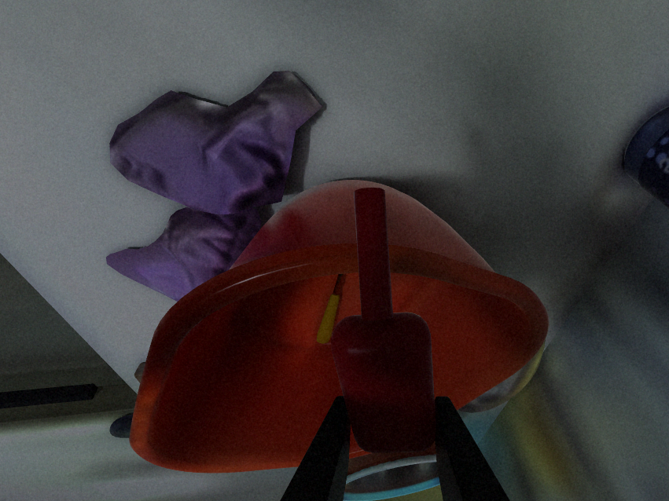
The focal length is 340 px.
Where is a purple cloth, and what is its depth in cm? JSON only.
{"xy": [233, 163], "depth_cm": 20.3}
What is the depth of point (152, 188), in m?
0.221
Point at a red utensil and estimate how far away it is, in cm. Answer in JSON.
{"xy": [402, 377], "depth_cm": 8.4}
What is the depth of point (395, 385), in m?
0.086
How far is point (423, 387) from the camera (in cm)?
8.7
